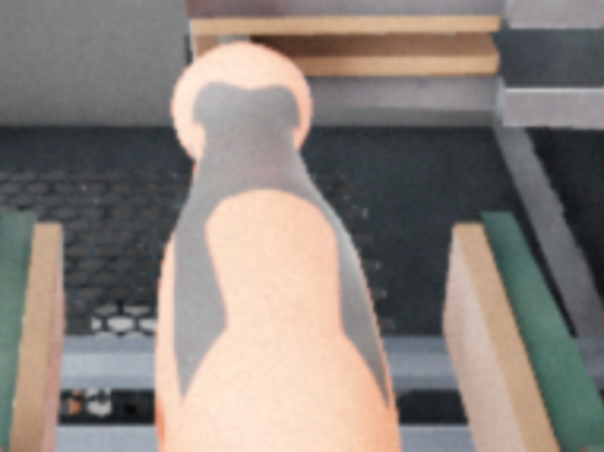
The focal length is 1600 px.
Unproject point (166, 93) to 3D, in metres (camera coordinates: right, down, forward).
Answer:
(-0.042, -0.041, 0.499)

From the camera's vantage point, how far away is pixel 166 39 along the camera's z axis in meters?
0.49

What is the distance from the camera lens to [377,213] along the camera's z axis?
0.47m

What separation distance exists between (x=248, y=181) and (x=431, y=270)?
26.1 cm

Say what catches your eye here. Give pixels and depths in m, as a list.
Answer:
- orange screwdriver [254,349]: 0.155 m

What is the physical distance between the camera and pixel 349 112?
0.51 meters

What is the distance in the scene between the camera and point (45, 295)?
0.17 meters

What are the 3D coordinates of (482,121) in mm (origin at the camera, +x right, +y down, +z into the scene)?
(57, -33, 515)

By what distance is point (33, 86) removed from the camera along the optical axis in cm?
49.4

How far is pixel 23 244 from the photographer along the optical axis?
0.18 metres

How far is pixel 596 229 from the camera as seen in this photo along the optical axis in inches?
18.33

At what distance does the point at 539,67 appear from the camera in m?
0.25

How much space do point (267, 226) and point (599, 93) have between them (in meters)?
0.09
